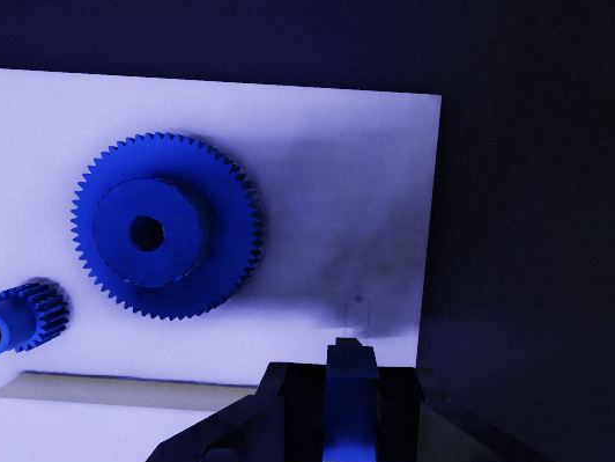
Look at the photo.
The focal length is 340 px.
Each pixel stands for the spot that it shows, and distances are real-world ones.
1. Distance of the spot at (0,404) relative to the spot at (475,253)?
The spot at (0,404) lies at a distance from the spot at (475,253) of about 17.6 centimetres.
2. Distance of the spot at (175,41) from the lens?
As far as I can tell, the spot at (175,41) is 12.8 centimetres from the camera.
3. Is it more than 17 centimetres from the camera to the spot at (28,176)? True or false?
false
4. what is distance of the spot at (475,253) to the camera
The spot at (475,253) sits 12.4 centimetres from the camera.
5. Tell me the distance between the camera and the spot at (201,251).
The distance between the lens and the spot at (201,251) is 11.0 centimetres.
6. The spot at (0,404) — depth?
The camera's distance to the spot at (0,404) comes out to 12.9 centimetres.
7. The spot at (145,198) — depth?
Relative to the camera, the spot at (145,198) sits at a depth of 10.8 centimetres.
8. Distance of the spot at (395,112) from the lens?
The depth of the spot at (395,112) is 11.6 centimetres.
